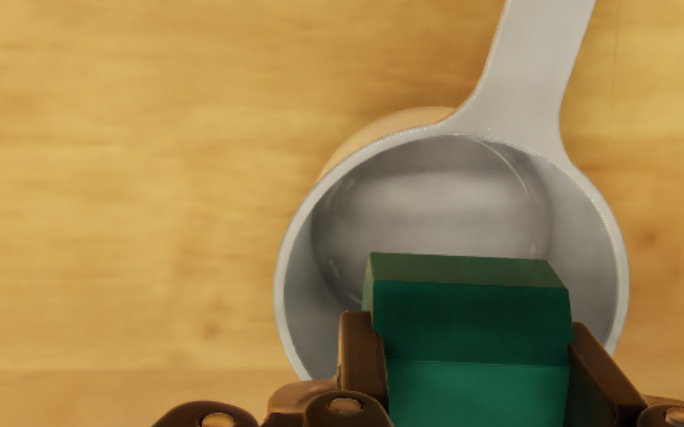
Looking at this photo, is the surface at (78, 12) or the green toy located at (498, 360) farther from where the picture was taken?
The surface at (78, 12).

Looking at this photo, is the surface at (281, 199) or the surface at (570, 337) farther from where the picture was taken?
The surface at (281, 199).

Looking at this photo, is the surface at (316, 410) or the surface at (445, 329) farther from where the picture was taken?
The surface at (445, 329).

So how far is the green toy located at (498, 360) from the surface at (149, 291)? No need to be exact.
0.15 meters.

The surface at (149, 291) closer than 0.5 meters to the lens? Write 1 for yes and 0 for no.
1

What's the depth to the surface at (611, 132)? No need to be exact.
0.25 meters.

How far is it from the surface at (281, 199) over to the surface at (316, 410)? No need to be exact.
0.14 meters.

